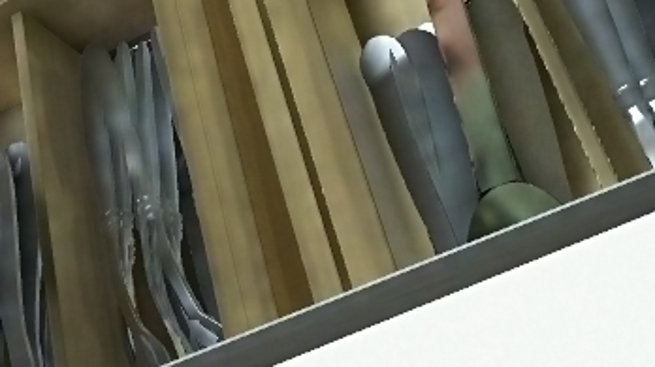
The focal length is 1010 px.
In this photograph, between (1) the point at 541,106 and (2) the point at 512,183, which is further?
(1) the point at 541,106

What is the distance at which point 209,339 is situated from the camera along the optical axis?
1.131 feet

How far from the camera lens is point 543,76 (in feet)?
1.125

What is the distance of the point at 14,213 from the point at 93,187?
35 millimetres

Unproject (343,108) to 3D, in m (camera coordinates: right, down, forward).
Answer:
(0.005, -0.023, 0.301)

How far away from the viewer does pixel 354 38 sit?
372mm

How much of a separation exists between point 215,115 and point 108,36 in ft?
0.382

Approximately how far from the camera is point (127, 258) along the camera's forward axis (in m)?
0.358

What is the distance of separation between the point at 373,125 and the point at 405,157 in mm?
21

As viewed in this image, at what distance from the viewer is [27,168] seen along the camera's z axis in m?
0.411

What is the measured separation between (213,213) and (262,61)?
0.169 ft

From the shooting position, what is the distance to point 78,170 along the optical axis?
0.378m

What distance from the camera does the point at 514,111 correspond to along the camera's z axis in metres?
0.316

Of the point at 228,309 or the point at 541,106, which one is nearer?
the point at 228,309

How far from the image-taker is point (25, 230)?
396mm

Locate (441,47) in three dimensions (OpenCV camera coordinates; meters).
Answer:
(0.036, -0.043, 0.320)

